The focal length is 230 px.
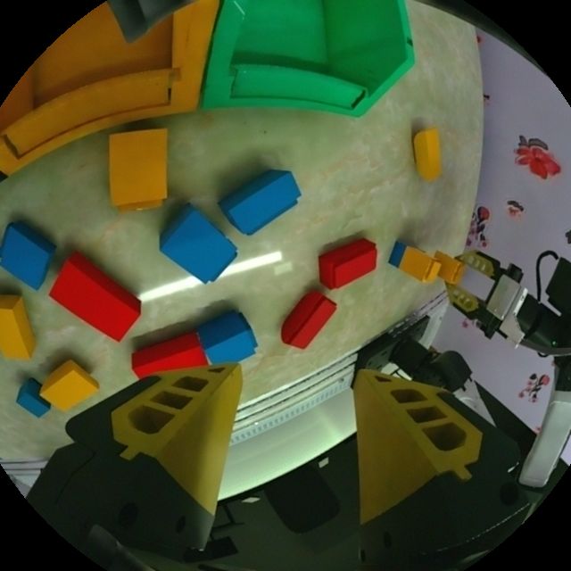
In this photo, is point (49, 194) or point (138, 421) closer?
point (138, 421)

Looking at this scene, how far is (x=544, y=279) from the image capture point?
29.0 cm

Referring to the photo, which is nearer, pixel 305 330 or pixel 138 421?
pixel 138 421

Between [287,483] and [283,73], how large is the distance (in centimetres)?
205.0

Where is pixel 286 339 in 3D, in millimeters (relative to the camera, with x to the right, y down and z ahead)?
(1, 54, 229)

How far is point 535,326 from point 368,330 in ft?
0.867

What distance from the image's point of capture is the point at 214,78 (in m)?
0.075

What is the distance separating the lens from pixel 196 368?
0.254 ft

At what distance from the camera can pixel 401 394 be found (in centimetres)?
6.6

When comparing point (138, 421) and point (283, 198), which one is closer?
point (138, 421)

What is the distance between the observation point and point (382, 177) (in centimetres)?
21.6

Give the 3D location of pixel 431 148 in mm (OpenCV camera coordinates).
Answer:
(170, -159, 199)

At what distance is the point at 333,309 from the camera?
235 mm

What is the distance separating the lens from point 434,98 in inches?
7.66

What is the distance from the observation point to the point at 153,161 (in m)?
0.094

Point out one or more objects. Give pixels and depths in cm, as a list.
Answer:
- yellow toy brick (68,392): 12.3 cm
- yellow-orange toy brick (133,171): 9.1 cm
- blue toy brick (246,208): 13.4 cm
- red toy brick (100,294): 11.5 cm

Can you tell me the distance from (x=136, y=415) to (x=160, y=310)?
0.458 feet

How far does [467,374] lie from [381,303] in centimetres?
20.7
